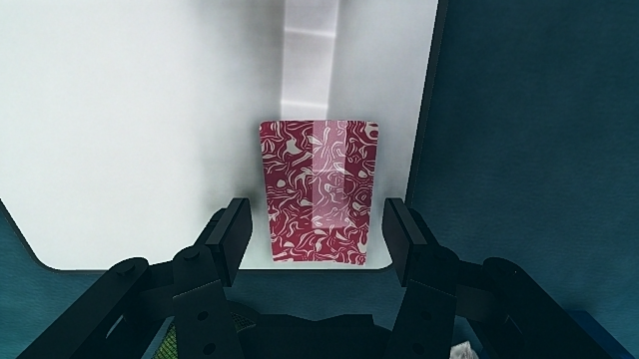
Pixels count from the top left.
Prompt: Which vertical adjustment, up or down in the camera picture, aims the jaws straight at the pink patterned rectangle?
Response: Up.

Prompt: How far does the spot at (x=510, y=216) sit to either side of the jaws in inches?
Response: Right by 5 in.

Prompt: What's the z-distance of the pink patterned rectangle from the camera in inches?
Response: 5 in.

Prompt: How far into the scene is the spot at (x=510, y=216), counting from the camera in inches?
Response: 6 in.

Prompt: Is the spot at (x=20, y=173) left or right of the gripper, and by how much in inches?
Response: Left by 6 in.

